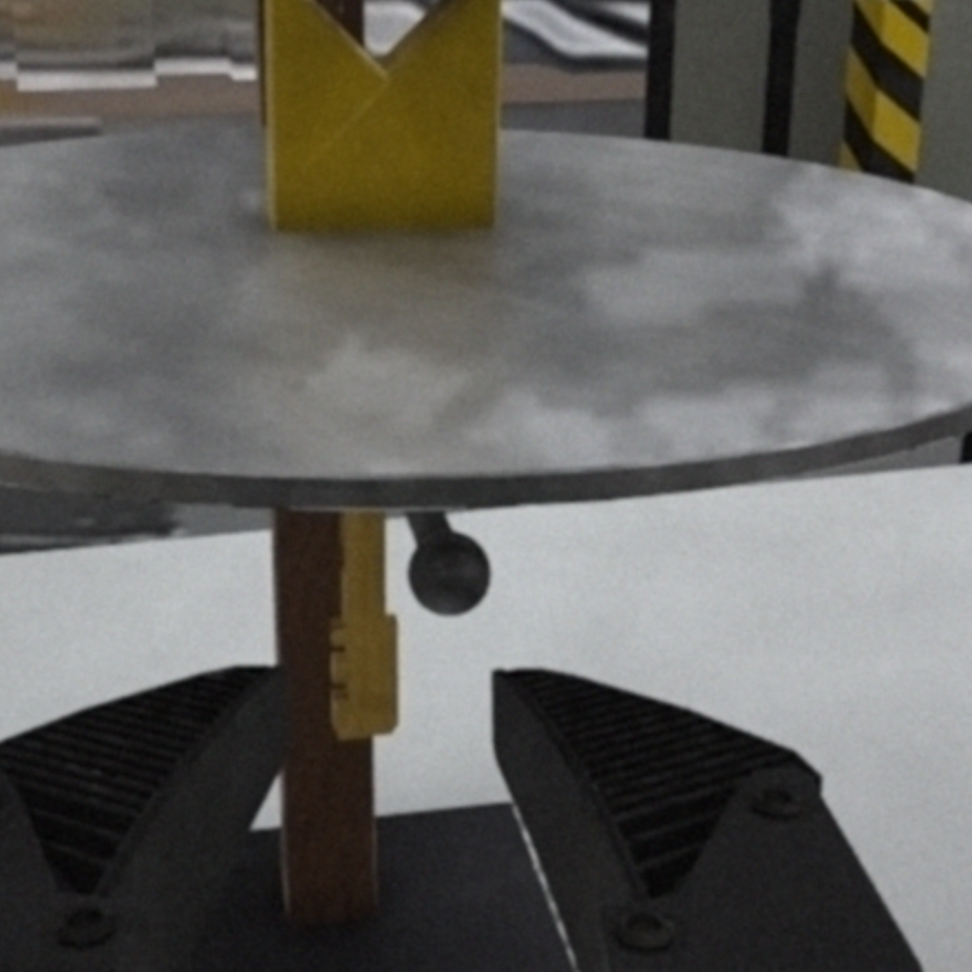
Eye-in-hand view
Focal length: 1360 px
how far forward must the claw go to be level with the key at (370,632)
Roughly 0.042 m.
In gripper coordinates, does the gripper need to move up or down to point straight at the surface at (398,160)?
Up.
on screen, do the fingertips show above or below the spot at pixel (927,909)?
Above.
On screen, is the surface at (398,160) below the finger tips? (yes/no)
No.
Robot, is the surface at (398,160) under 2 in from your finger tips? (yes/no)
No.
